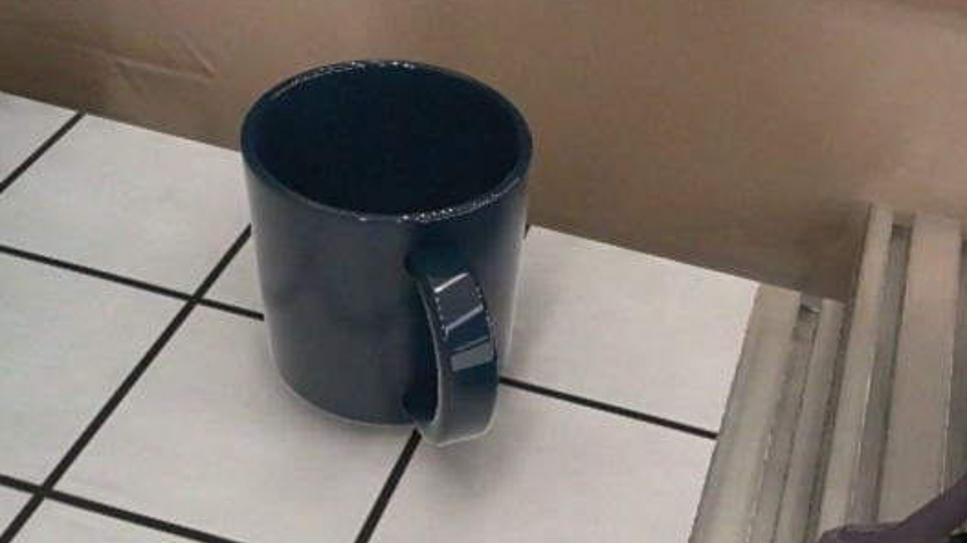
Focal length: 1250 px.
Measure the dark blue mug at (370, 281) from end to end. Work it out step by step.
Actual span: about 12.0 cm
Edges: (355, 421), (395, 60)
Span in the image = sqrt((395 - 355)^2 + (421 - 60)^2) = 363 px
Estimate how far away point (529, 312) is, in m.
0.47
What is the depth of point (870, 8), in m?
0.50
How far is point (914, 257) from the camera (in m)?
0.53
